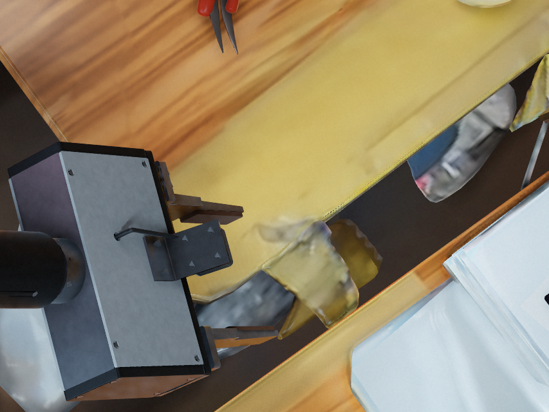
Q1. In this picture, how far from the camera is the thread snips near (201,10)?
A1. 1.57 metres

Q2. The spot at (291,360) and the spot at (94,247): which of them is farther from the lens?
A2. the spot at (291,360)

Q3. Is the distance from the camera to the spot at (179,168) greater than the distance to the spot at (39,183)? Yes or no?
A3. yes

Q4. How far into the scene is the spot at (244,309), counting from the camera?
A4. 1.73 metres

Q5. depth check: the spot at (216,336) vs the spot at (513,206), which is farther
A5. the spot at (513,206)

Q6. Measure the thread snips near (201,10) to the spot at (513,206), straight line.
A6. 0.26 metres

Q7. Find the real distance, not the image one, between the spot at (179,168) and the spot at (244,309).
A7. 0.22 metres

